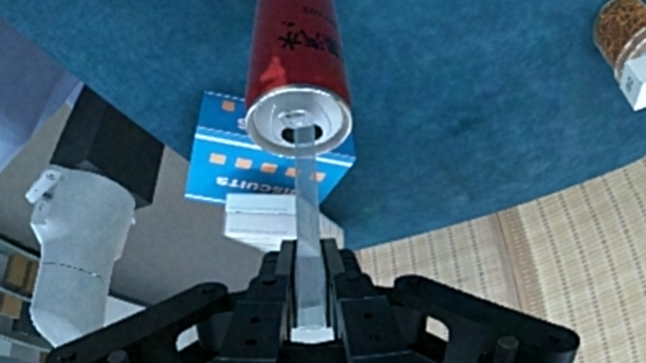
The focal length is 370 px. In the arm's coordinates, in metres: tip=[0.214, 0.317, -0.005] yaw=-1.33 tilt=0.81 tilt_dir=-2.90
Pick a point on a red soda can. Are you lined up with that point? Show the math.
Red soda can: pixel (289, 2)
Spot straight below the gripper: (304, 125)
Error right in the picture ~ -0.006 m
Error up in the picture ~ 0.032 m
Picture right, in the arm's axes = (cos(yaw), sin(yaw)) = (cos(-1.33), sin(-1.33)) = (0.238, -0.971)
Picture up, in the arm's axes = (-sin(yaw), cos(yaw)) = (0.971, 0.238)
Move = error right * picture right + error up * picture up = -0.006 * (0.238, -0.971) + 0.032 * (0.971, 0.238) = (0.030, 0.013) m
New position = tip + move = (0.214, 0.317) + (0.030, 0.013) = (0.244, 0.330) m
Length of the move = sqrt(0.030**2 + 0.013**2) = 0.033 m
Lined up (within 0.02 m)? 0.033 >= 0.02, so no
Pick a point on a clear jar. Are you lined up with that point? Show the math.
Clear jar: pixel (636, 15)
Spot straight below the gripper: (304, 125)
Error right in the picture ~ 0.319 m
Error up in the picture ~ 0.031 m
Picture right, in the arm's axes = (cos(yaw), sin(yaw)) = (cos(-1.33), sin(-1.33)) = (0.238, -0.971)
Picture up, in the arm's axes = (-sin(yaw), cos(yaw)) = (0.971, 0.238)
Move = error right * picture right + error up * picture up = 0.319 * (0.238, -0.971) + 0.031 * (0.971, 0.238) = (0.106, -0.302) m
New position = tip + move = (0.214, 0.317) + (0.106, -0.302) = (0.320, 0.015) m
Length of the move = sqrt(0.106**2 + (-0.302)**2) = 0.320 m
Lined up (within 0.02 m)? 0.320 >= 0.02, so no
